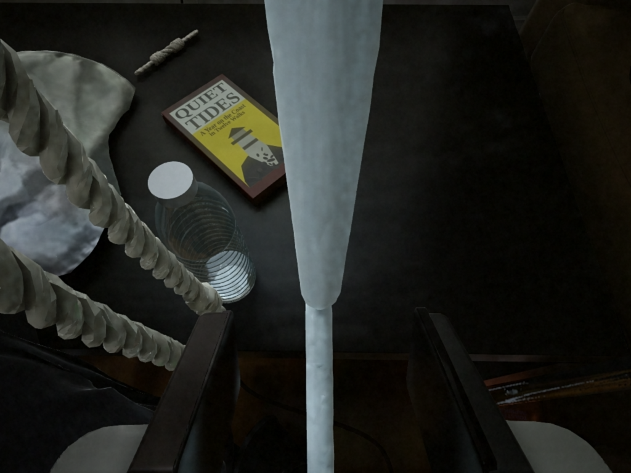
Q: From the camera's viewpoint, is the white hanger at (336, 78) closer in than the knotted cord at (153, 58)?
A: yes
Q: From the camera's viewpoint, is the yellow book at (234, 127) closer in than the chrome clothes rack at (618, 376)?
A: no
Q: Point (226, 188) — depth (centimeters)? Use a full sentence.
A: The distance from the camera to point (226, 188) is 49.3 cm.
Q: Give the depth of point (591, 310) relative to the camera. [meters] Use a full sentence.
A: The distance between the lens and point (591, 310) is 0.423 m.
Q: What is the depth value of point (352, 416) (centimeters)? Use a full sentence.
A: Point (352, 416) lies at roughly 79.0 cm from the camera.
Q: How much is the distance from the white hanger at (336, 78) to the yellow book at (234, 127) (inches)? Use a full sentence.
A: The Euclidean distance from the white hanger at (336, 78) to the yellow book at (234, 127) measures 20.3 in.
